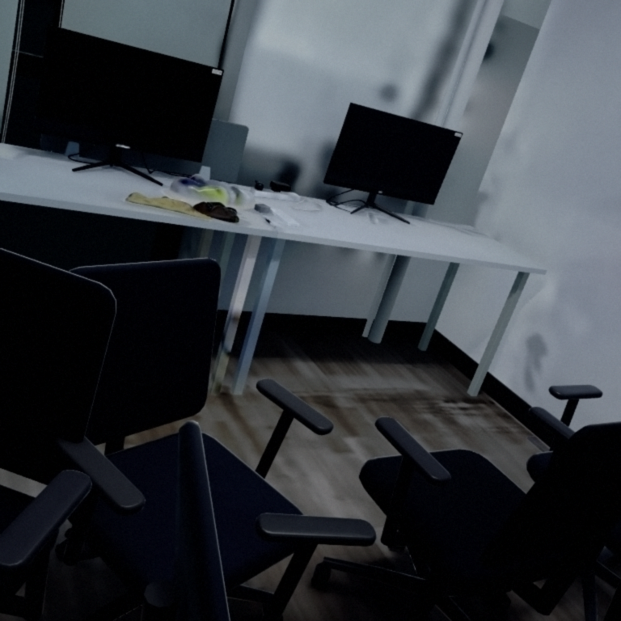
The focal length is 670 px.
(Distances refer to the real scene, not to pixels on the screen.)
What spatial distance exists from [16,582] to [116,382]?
0.50 m

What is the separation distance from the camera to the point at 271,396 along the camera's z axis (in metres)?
1.73

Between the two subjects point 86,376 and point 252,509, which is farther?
point 252,509

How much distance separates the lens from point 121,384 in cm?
159.6

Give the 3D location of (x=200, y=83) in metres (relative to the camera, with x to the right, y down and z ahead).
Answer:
(-0.416, -0.855, 2.526)

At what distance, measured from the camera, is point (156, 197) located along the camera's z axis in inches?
92.60

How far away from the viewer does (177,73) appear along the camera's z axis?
8.115 ft

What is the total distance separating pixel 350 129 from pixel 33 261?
6.373ft

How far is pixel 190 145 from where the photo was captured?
2640 millimetres

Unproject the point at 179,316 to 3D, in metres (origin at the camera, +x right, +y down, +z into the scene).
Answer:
(-0.327, 0.015, 1.678)

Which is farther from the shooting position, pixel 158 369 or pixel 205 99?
pixel 205 99

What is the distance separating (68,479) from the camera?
1.16m

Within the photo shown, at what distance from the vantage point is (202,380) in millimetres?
1804

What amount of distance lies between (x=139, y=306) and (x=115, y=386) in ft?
0.65

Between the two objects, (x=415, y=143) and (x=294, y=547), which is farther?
(x=415, y=143)

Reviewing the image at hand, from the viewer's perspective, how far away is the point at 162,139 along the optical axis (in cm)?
258.2

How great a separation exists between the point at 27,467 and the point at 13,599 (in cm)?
25.4
